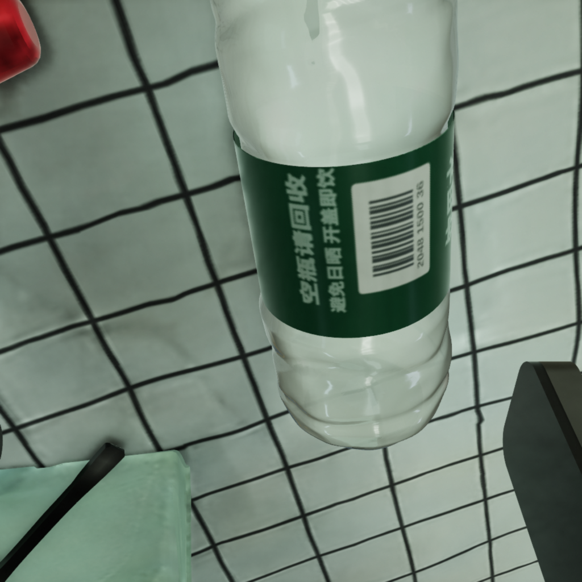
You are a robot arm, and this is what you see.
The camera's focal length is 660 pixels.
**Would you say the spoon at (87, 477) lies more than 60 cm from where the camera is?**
no

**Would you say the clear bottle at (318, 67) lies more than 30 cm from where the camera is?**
no

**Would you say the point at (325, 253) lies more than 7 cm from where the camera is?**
yes

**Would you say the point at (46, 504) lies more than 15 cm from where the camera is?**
yes

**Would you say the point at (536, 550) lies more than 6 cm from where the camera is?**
yes

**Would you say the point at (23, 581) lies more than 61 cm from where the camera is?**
no

